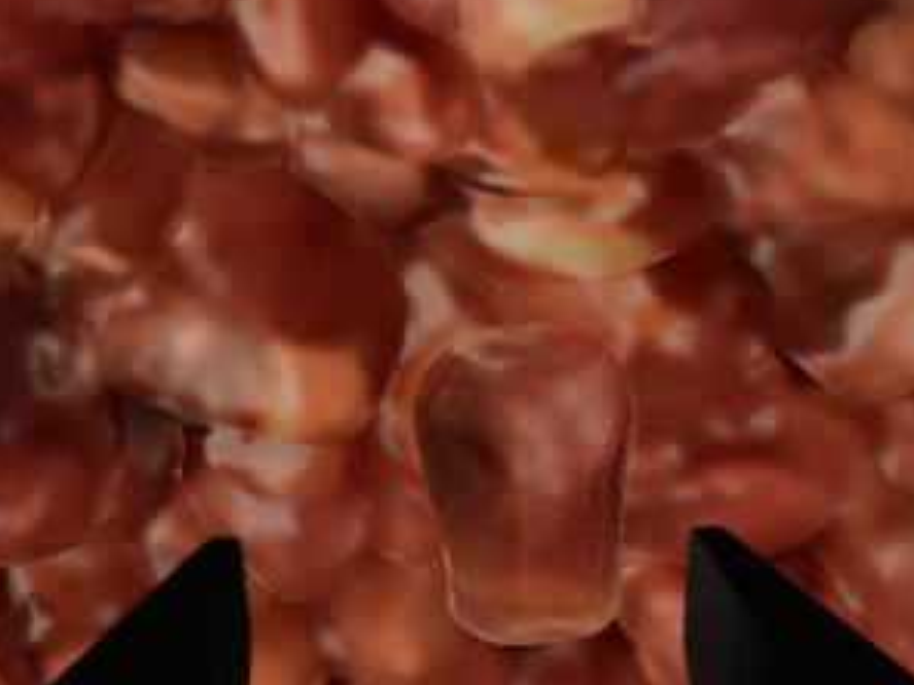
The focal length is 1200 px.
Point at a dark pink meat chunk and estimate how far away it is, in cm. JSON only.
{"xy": [557, 523], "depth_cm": 11.9}
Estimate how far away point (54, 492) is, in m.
0.141
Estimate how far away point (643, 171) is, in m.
0.137
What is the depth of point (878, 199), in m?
0.132
